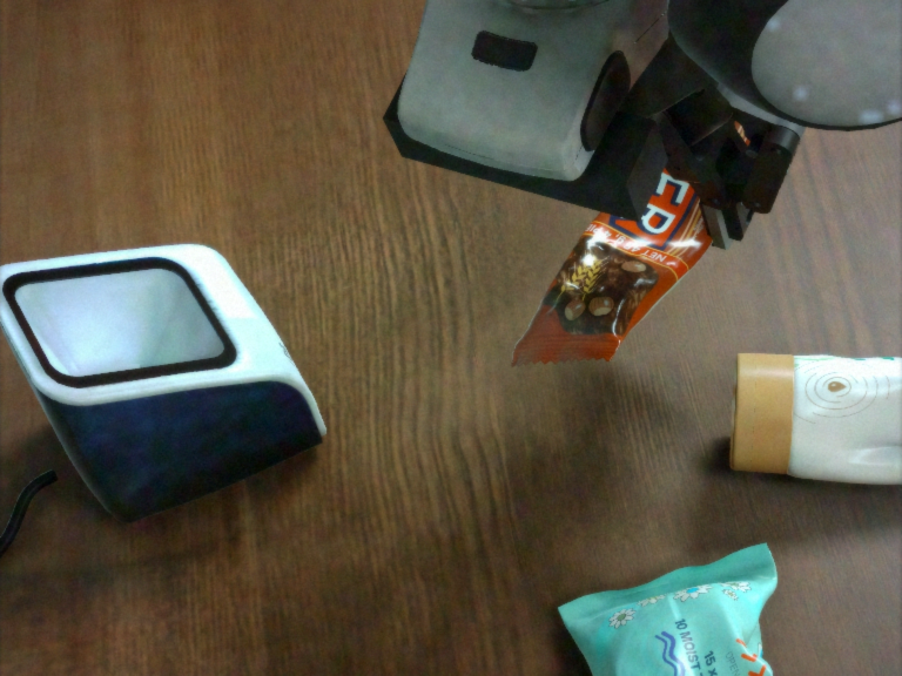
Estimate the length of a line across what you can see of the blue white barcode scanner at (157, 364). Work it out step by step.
Real span ≈ 10.9 cm
Endpoints: (98, 252), (223, 488)
Apparent span = √((223 - 98)² + (488 - 252)²) = 267 px
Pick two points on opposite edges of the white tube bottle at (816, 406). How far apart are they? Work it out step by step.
Real span ≈ 4.9 cm
Endpoints: (815, 479), (818, 355)
Apparent span = √((818 - 815)² + (479 - 355)²) = 124 px
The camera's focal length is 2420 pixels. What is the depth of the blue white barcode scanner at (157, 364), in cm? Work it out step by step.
Depth = focal length × real span / apparent span = 2420 × 10.9 / 267 = 98.8 cm
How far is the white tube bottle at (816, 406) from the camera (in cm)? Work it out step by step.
Depth = focal length × real span / apparent span = 2420 × 4.9 / 124 = 95.6 cm
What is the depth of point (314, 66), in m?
1.175
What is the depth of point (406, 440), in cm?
100.1
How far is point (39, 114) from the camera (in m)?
1.170
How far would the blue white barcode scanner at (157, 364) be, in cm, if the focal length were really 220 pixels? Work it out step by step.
Depth = focal length × real span / apparent span = 220 × 10.9 / 267 = 9.0 cm
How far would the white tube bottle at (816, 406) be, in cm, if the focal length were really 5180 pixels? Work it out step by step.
Depth = focal length × real span / apparent span = 5180 × 4.9 / 124 = 204.7 cm
